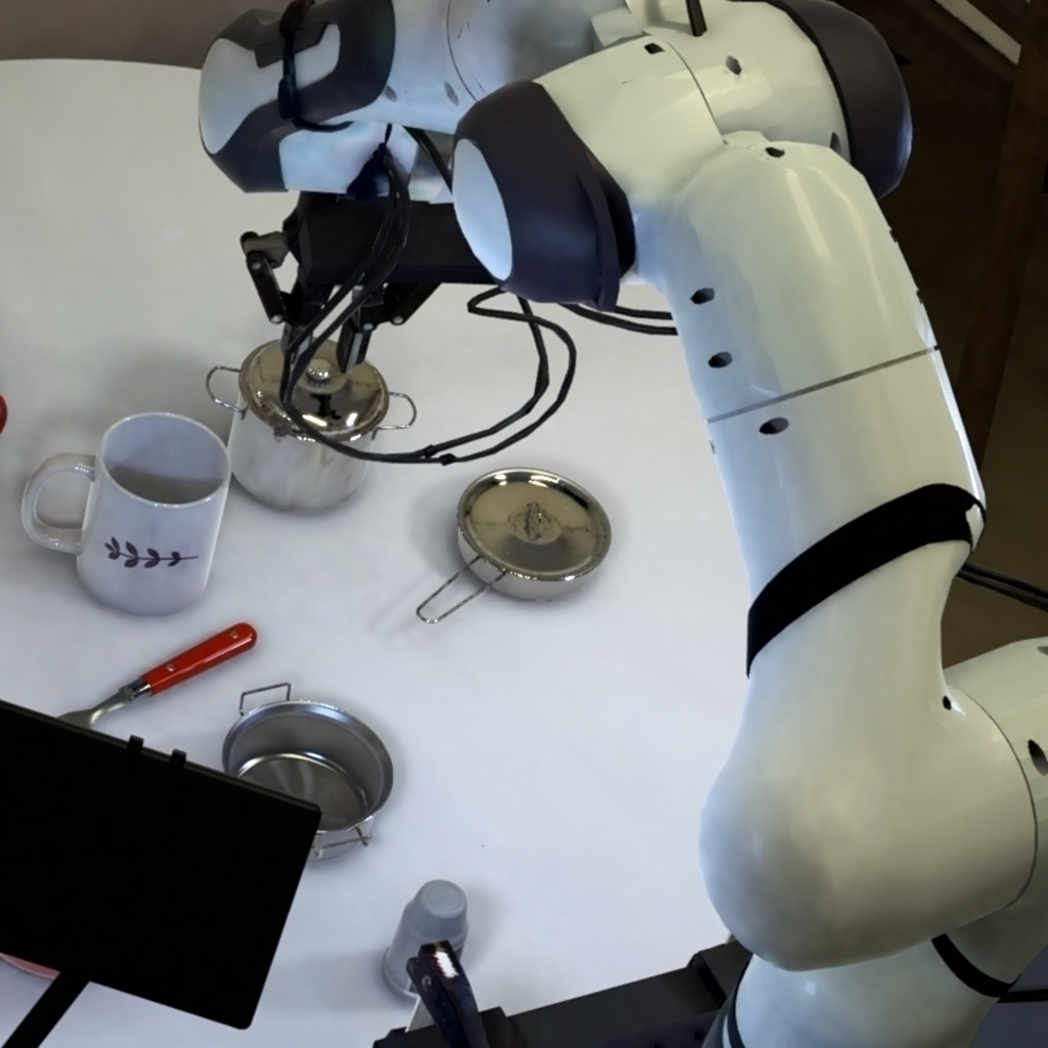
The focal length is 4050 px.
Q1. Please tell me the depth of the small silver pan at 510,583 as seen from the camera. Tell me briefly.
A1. Approximately 2.54m.

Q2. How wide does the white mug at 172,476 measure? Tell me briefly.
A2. Just about 0.12m.

